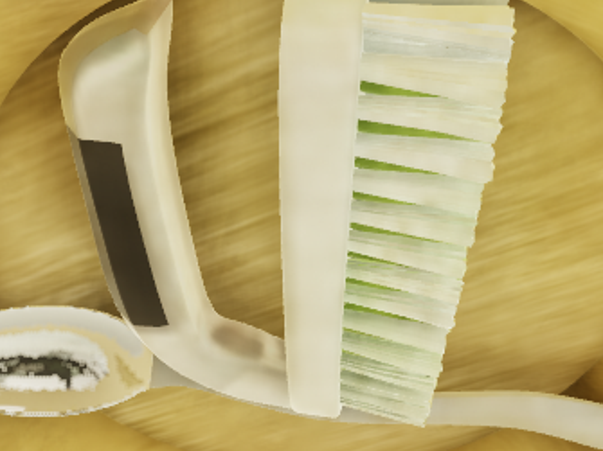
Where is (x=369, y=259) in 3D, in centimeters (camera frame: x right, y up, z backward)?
(1.1, -0.6, -12.5)

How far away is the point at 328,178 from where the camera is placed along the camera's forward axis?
0.111 meters

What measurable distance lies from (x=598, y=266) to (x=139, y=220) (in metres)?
0.105

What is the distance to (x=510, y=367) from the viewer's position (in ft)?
0.659

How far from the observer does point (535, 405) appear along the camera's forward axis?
188 mm

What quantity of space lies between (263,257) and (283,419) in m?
0.060

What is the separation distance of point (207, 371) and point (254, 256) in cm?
2.8

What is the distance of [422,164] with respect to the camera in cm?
10.6

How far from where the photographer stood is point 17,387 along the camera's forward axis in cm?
18.1

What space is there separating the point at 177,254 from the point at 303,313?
0.095 ft

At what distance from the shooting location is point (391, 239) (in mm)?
119

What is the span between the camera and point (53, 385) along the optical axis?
18.4 centimetres

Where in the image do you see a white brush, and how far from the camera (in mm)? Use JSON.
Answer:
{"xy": [436, 53], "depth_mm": 100}

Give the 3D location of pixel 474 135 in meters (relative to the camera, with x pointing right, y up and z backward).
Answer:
(0.022, 0.011, -0.100)

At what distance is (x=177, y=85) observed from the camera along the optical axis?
148 mm
